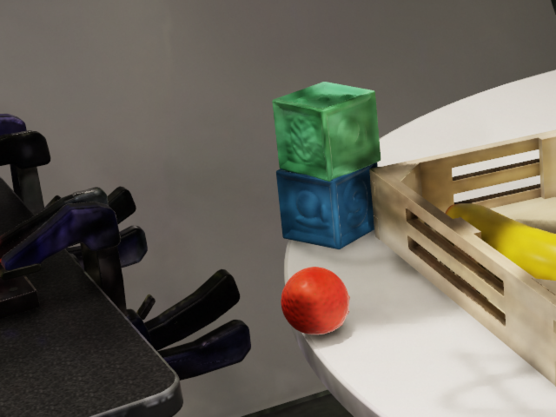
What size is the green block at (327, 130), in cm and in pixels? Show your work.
Actual span ≈ 7.4 cm
Edges: (276, 136), (377, 126)
Apparent span = √((377 − 276)² + (136 − 126)²) = 101 px
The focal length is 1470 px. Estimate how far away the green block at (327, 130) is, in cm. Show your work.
Distance = focal length × actual span ÷ apparent span = 1470 × 7.4 ÷ 101 = 107.7 cm
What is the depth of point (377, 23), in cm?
229.1
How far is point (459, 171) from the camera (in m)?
1.196
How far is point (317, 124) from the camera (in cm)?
104.2
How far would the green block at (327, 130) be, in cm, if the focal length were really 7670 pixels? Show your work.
Distance = focal length × actual span ÷ apparent span = 7670 × 7.4 ÷ 101 = 562.0 cm
